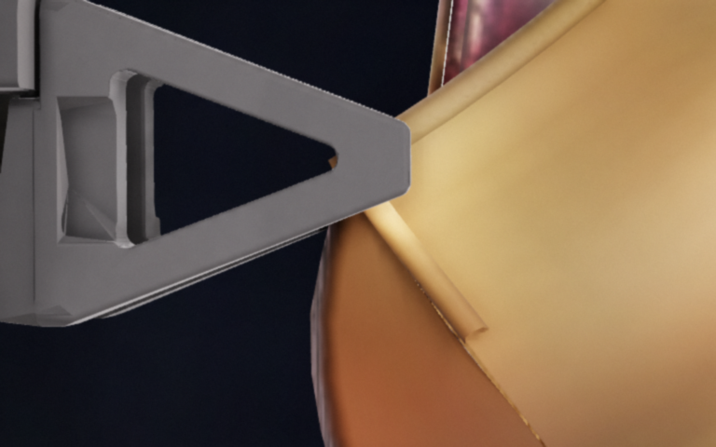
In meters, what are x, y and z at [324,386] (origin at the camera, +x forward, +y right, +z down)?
(0.538, -0.007, 0.035)

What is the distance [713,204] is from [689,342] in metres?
0.029

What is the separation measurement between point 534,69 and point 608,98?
0.016m

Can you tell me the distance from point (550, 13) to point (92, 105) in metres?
0.096

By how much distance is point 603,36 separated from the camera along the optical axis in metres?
0.527

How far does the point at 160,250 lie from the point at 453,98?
2.70 inches

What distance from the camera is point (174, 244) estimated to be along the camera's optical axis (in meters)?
0.518

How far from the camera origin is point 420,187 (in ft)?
1.751

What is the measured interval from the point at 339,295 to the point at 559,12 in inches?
2.97

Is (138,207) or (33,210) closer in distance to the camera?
(33,210)

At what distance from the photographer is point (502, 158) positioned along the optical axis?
53.2cm

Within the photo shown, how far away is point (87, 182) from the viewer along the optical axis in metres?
0.521

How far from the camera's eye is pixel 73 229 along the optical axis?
519 millimetres

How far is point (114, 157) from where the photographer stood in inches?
20.50

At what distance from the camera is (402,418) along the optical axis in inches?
20.84

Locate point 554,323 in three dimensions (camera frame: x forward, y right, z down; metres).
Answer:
(0.519, 0.040, 0.020)

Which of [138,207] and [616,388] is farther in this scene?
[138,207]

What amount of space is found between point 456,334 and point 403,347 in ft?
0.040

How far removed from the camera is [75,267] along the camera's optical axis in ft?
1.682

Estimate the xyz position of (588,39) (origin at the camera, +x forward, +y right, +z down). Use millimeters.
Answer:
(527, 48, -38)
